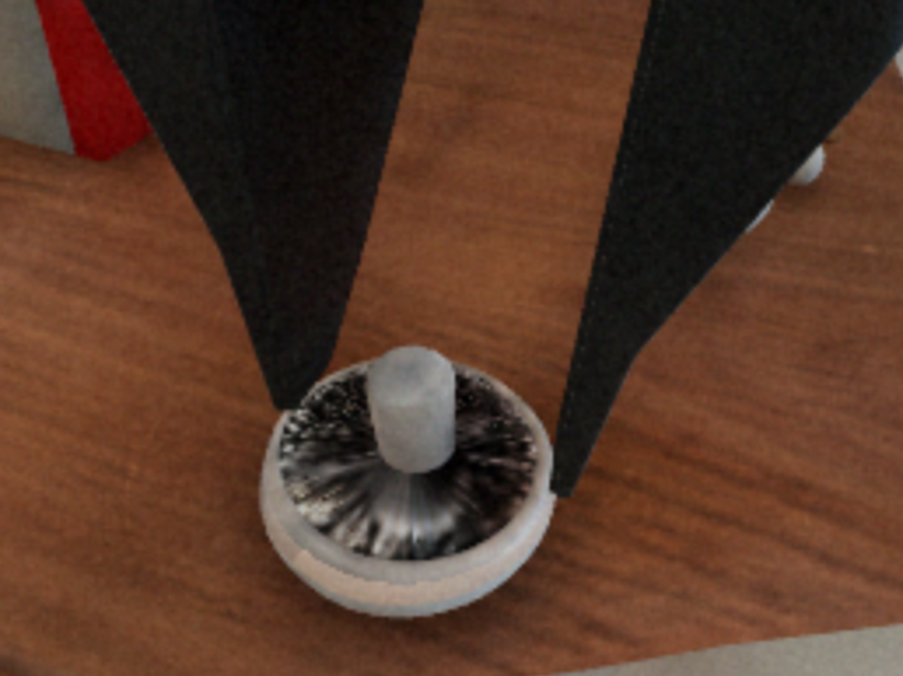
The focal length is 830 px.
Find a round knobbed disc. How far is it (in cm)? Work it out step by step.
Pixel: (358, 502)
Edges: (308, 584), (507, 385)
Span in pixels = sqrt((507 - 308)**2 + (584 - 385)**2) = 281 px
Real span ~ 4.6 cm
Depth = focal length * real span / span in pixels = 830 * 4.6 / 281 = 13.6 cm
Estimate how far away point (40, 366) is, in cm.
16.7
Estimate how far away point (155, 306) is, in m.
0.18
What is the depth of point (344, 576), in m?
0.12
